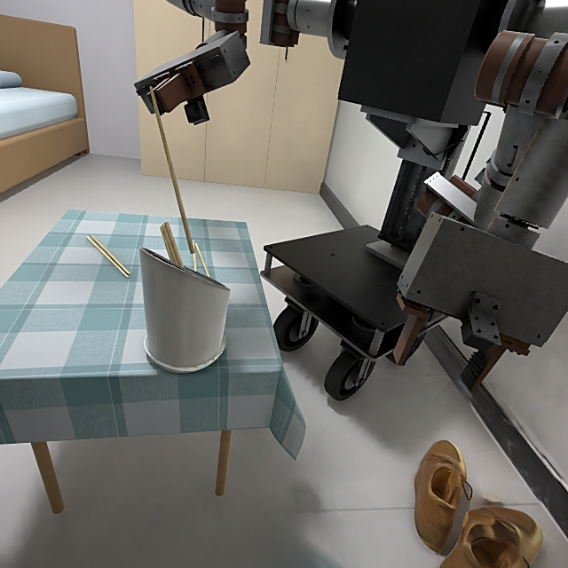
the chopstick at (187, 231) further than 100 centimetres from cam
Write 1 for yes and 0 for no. 0
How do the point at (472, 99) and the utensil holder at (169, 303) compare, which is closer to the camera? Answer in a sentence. Weighing the point at (472, 99) against the utensil holder at (169, 303) for camera distance, the nearer is the utensil holder at (169, 303).
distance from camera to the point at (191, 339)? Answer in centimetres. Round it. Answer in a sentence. The camera is separated from the point at (191, 339) by 49 centimetres.
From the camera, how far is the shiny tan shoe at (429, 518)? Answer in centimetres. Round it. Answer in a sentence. In camera coordinates, the shiny tan shoe at (429, 518) has a depth of 77 centimetres.
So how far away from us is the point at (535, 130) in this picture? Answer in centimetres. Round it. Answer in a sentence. As far as I can tell, the point at (535, 130) is 35 centimetres from the camera.
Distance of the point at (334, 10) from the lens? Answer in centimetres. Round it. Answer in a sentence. The point at (334, 10) lies at roughly 84 centimetres from the camera.
